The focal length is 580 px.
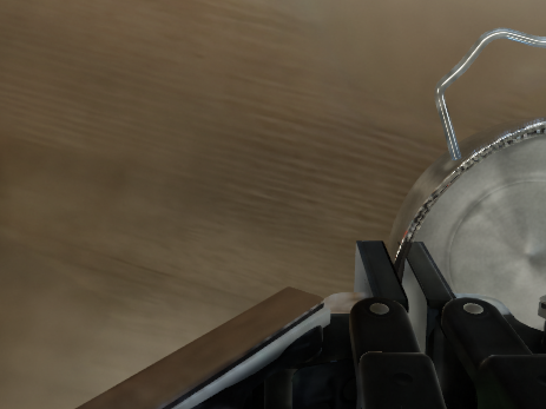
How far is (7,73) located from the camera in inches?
9.20

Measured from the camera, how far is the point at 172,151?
244 millimetres

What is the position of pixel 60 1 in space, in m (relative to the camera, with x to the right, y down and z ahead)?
(-0.084, -0.081, 0.224)

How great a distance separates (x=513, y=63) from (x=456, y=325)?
0.152 meters

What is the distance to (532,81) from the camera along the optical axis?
233 mm

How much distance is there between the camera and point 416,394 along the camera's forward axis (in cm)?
9.1

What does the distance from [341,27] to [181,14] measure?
6.4 cm

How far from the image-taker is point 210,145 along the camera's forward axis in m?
0.243

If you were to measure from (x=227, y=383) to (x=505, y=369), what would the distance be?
45 millimetres

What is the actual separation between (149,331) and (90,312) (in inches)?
1.08

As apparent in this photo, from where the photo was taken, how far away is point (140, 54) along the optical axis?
0.231 m

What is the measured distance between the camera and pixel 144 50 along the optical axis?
0.230 m

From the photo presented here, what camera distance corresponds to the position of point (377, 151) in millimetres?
244

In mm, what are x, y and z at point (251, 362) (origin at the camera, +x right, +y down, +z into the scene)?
(-3, 26, 104)

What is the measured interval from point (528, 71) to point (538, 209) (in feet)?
0.269

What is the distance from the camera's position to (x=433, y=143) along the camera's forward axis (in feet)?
0.795

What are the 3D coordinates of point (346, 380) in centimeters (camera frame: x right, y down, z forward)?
(1.4, 3.4, 12.0)

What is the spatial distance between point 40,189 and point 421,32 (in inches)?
6.77
